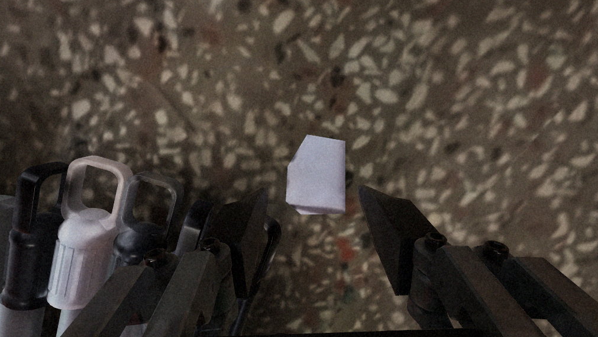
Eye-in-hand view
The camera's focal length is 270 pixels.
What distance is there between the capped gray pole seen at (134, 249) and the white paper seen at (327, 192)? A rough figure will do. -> 11 centimeters.
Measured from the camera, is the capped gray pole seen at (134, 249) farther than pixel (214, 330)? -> Yep.
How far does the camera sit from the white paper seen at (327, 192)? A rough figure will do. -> 15 centimeters.
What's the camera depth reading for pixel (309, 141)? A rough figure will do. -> 15 centimeters.
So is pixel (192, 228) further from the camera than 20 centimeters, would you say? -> Nope.
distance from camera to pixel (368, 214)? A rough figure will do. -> 12 centimeters.
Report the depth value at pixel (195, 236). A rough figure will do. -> 14 centimeters.
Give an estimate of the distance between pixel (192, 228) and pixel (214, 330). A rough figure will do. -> 7 centimeters.
